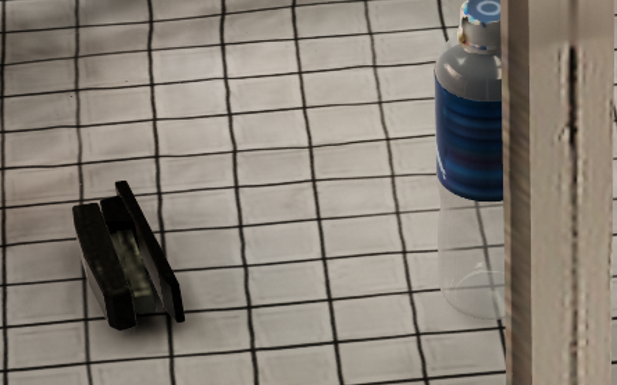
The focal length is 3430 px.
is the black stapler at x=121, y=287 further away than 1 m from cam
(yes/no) Yes
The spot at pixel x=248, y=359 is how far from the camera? 1.98 m
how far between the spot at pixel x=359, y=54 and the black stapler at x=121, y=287 0.30 m
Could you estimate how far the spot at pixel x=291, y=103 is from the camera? 2.18 m
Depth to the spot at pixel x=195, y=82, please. 2.20 m
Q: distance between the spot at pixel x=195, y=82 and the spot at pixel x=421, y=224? 0.21 m
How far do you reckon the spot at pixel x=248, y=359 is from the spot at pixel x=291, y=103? 0.25 m
